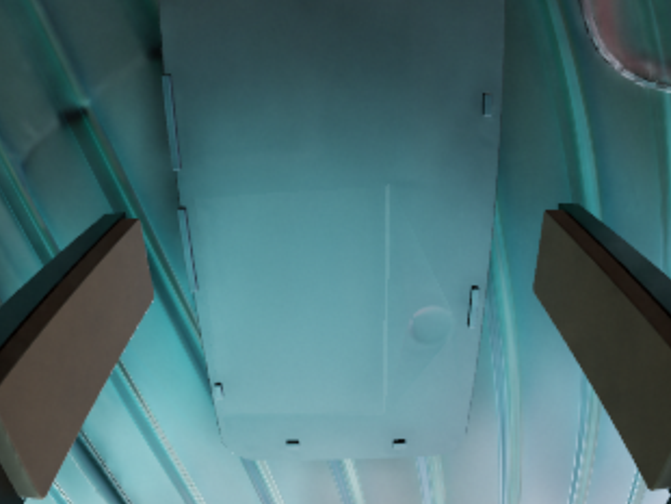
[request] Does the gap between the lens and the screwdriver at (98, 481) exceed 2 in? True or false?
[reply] true
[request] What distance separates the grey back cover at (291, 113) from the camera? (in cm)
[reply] 8.7
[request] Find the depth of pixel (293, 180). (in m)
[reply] 0.092
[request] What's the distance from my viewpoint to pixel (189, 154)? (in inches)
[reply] 3.5
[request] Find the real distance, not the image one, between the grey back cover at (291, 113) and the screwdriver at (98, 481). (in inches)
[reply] 4.0
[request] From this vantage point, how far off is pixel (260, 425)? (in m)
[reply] 0.114
